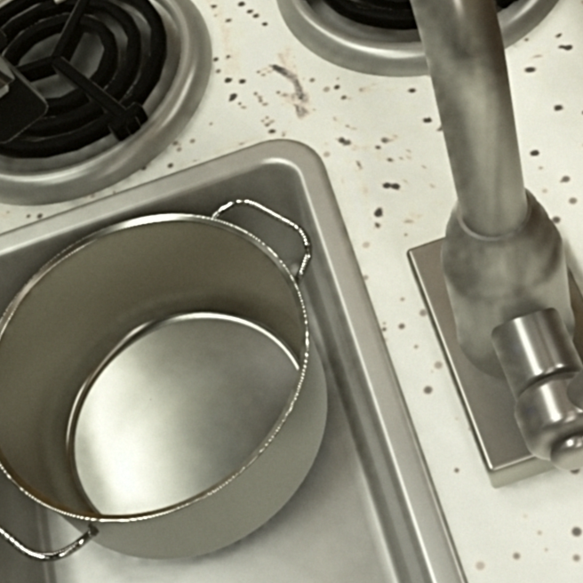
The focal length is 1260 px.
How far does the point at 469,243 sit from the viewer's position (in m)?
0.369

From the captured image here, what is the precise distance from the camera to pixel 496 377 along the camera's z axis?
1.386ft

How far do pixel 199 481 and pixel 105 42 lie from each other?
194 mm

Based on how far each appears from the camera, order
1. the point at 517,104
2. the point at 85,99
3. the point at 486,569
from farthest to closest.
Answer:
the point at 85,99
the point at 517,104
the point at 486,569

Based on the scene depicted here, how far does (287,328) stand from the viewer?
53.2cm

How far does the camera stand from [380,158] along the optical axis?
19.81 inches

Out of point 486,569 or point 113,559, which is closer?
point 486,569

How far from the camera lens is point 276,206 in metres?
0.531

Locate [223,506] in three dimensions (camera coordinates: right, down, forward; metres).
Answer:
(-0.024, 0.077, 0.457)

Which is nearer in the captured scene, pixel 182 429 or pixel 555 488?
pixel 555 488

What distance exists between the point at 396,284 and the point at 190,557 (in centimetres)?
13.5

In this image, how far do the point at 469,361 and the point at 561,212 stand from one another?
0.079 m

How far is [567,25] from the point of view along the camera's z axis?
51.6 centimetres

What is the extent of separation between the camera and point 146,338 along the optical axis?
55.3 centimetres

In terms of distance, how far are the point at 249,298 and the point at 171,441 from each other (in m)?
0.068

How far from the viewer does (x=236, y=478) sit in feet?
1.468

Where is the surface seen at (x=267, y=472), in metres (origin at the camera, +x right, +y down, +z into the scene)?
(-0.009, 0.065, 0.461)
